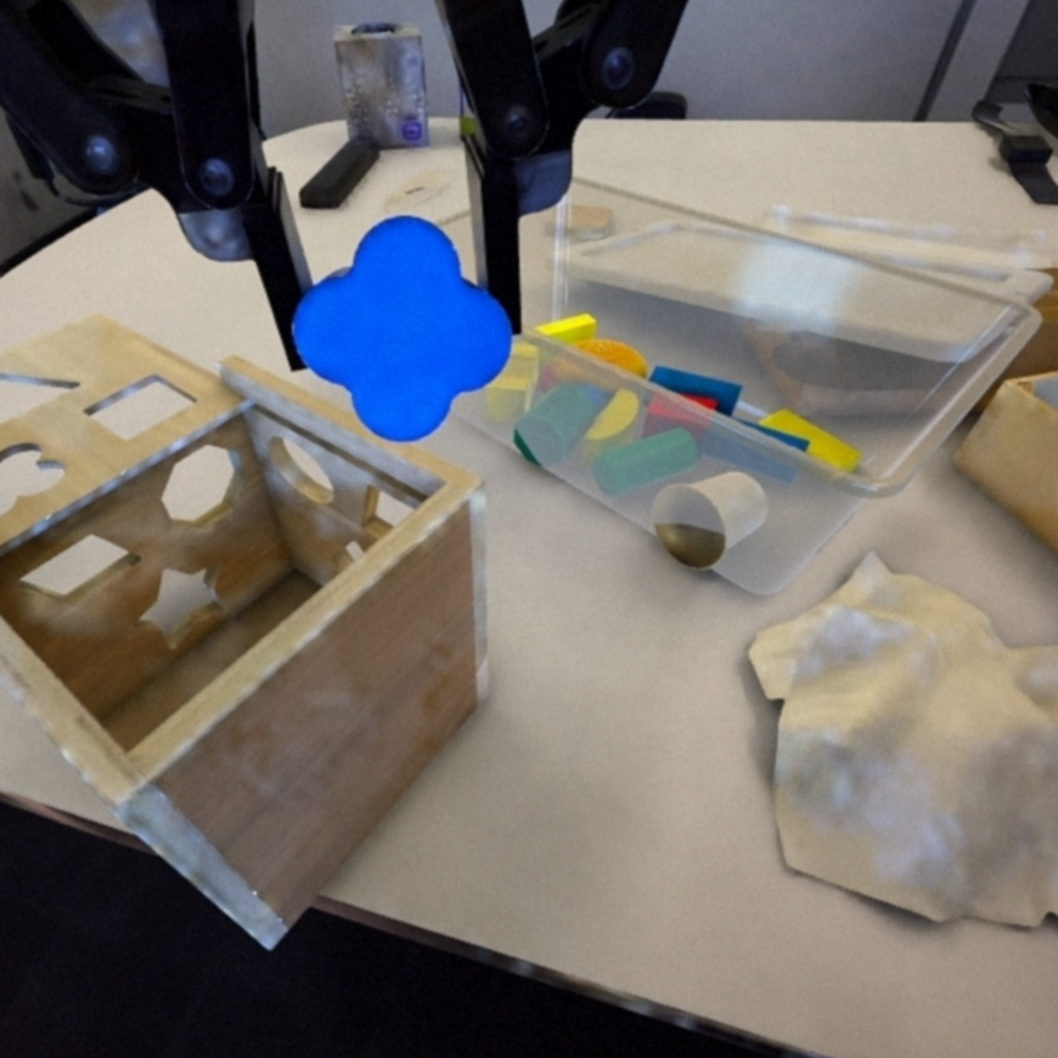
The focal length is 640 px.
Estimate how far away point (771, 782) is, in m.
0.285
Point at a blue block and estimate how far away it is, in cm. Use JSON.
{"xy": [386, 342], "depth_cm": 12.8}
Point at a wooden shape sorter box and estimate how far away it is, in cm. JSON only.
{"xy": [279, 709], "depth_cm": 17.9}
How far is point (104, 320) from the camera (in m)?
0.332
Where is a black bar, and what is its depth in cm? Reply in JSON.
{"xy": [318, 197], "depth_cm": 76.6}
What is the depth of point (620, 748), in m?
0.299
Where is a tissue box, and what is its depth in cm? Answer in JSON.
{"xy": [381, 82], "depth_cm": 86.8}
